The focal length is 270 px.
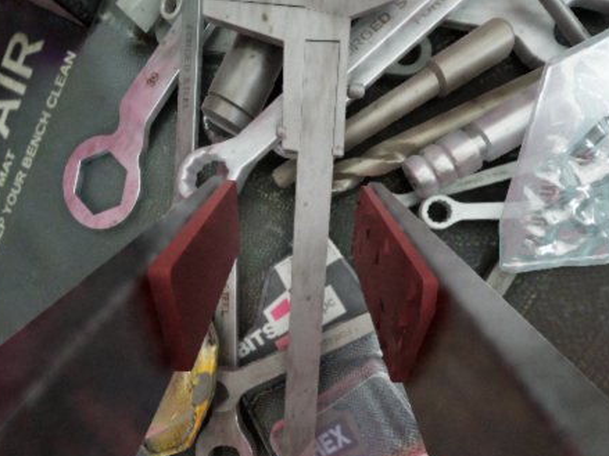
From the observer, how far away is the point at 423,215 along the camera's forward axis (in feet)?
0.414

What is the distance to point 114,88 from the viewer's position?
17.6 cm

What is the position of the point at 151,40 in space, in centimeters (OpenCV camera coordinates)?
(-9.8, -11.9, 17.2)

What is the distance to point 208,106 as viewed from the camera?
0.410 ft

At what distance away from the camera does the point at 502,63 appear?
0.448ft

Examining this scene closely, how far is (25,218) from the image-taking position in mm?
187

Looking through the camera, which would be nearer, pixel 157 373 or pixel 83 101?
pixel 157 373

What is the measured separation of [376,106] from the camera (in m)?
0.132

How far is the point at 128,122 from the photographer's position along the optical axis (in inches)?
6.37

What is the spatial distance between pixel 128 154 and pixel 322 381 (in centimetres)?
17.7

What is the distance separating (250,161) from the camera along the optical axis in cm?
12.6

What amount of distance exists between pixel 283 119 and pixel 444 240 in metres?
0.097

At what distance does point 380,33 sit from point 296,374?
16.0 cm

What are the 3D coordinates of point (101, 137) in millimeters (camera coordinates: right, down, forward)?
(-131, -58, 170)

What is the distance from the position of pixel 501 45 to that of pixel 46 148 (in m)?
0.274

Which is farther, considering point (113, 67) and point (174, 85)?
point (113, 67)
